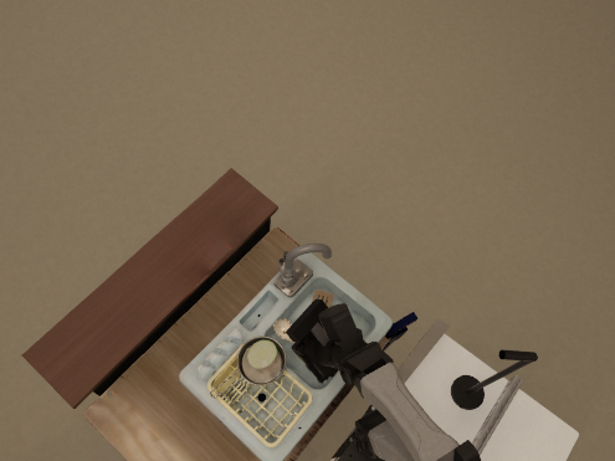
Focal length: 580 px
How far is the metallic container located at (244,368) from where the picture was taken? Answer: ~1190 mm
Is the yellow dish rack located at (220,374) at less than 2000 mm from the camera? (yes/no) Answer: yes
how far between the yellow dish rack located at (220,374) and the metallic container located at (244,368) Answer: ~49 mm
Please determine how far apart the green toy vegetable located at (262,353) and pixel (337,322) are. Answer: ~220 mm
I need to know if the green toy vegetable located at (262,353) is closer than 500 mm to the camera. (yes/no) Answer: no
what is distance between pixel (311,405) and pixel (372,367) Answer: ~254 mm
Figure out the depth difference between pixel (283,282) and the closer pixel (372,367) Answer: ~272 mm
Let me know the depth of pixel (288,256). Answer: ~1138 mm
